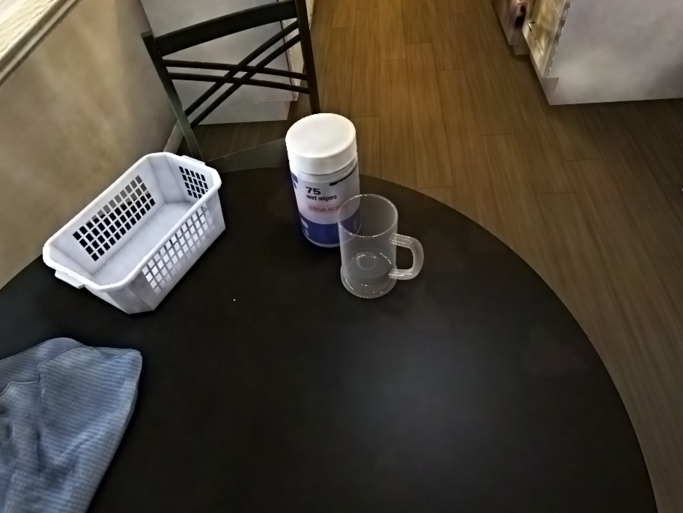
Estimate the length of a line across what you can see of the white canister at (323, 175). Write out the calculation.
Physical span ≈ 22.7 cm
Endpoints: (318, 114), (330, 247)
Apparent span = sqrt((330 - 318)^2 + (247 - 114)^2) = 134 px
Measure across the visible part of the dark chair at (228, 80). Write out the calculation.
Physical span ≈ 44.0 cm
Endpoints: (168, 98), (313, 57)
Apparent span = sqrt((313 - 168)^2 + (98 - 57)^2) = 151 px
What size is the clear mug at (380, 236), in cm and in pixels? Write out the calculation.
Physical span ≈ 16.1 cm
Endpoints: (378, 195), (383, 294)
Apparent span = sqrt((383 - 378)^2 + (294 - 195)^2) = 99 px
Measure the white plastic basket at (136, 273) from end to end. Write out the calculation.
Physical span ≈ 29.8 cm
Endpoints: (87, 288), (208, 166)
Apparent span = sqrt((208 - 87)^2 + (288 - 166)^2) = 172 px
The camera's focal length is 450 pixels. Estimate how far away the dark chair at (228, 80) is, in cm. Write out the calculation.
Depth = focal length * physical span / apparent span = 450 * 44.0 / 151 = 131.1 cm
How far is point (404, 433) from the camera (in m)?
0.58
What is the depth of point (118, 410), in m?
0.65
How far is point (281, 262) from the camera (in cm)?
79.2
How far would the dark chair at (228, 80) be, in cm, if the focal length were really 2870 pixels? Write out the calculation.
Depth = focal length * physical span / apparent span = 2870 * 44.0 / 151 = 836.3 cm
